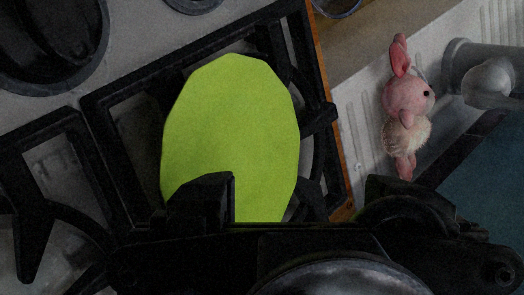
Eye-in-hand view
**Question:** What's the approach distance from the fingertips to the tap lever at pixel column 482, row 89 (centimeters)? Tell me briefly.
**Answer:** Approx. 20.4 cm.

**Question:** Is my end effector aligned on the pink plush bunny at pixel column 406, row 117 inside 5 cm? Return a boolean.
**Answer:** False

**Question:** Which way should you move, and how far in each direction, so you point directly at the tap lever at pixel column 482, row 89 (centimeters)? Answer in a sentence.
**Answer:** Move 15.0 cm to the right and 3.8 cm up.

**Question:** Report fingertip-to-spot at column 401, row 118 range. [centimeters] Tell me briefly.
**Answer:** 19.1 cm, roughly.

